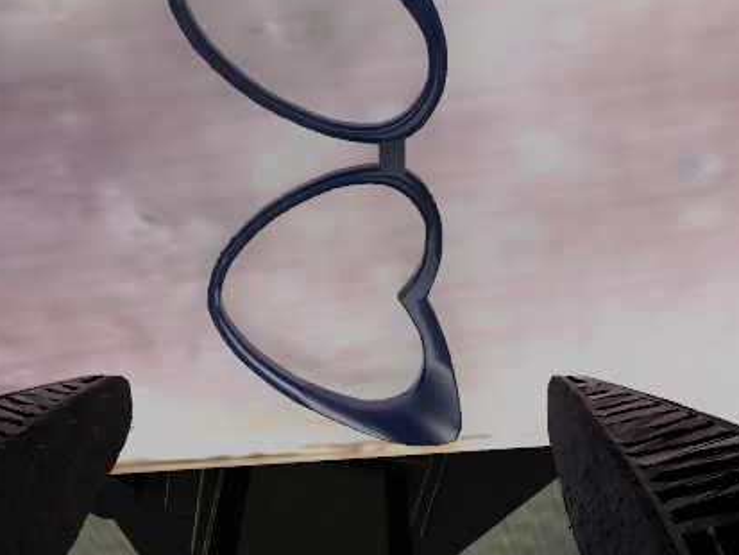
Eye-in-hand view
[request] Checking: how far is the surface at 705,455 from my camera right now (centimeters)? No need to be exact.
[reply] 10 cm
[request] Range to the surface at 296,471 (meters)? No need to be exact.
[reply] 0.61 m
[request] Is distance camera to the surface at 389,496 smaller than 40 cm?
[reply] no
